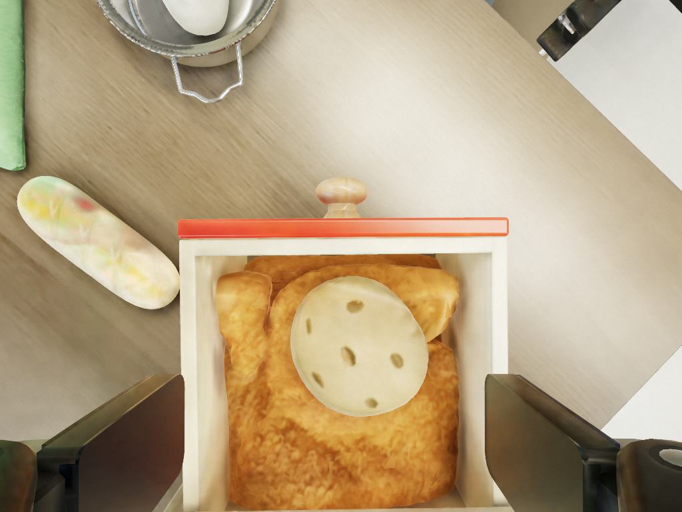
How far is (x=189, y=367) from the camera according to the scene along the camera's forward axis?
0.143m

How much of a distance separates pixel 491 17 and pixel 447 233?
17.0 centimetres

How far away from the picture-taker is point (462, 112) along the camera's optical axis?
240 millimetres

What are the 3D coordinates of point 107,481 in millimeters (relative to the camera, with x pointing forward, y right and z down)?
(62, -35, 34)

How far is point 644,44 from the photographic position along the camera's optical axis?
953 millimetres

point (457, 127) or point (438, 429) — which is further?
point (457, 127)

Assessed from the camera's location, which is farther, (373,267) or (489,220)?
(373,267)

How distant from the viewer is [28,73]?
9.40 inches

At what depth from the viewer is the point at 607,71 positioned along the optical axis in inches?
37.49

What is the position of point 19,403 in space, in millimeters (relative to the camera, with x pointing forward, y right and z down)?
(241, -187, 86)

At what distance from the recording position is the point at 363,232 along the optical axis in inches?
5.59

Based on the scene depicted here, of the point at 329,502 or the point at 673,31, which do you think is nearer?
the point at 329,502

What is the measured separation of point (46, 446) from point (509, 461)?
0.077m

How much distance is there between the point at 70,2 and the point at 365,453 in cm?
28.9

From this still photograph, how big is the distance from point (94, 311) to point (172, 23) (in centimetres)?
17.2

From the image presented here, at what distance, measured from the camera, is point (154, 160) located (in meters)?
0.240

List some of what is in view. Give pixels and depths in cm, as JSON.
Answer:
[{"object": "toy loaf", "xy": [140, 277], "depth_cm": 21.8}, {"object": "toy potato", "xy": [357, 337], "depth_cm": 14.5}]

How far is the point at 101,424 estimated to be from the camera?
0.064 m
